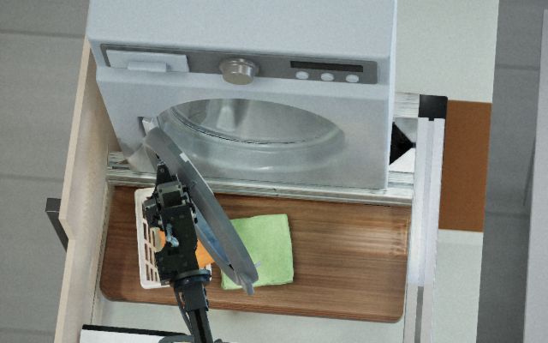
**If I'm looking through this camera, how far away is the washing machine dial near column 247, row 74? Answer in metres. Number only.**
2.44

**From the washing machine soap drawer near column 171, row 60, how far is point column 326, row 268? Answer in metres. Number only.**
0.49

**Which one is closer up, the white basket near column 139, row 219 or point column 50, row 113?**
white basket near column 139, row 219

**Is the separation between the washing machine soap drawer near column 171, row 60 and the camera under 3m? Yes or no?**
Yes.

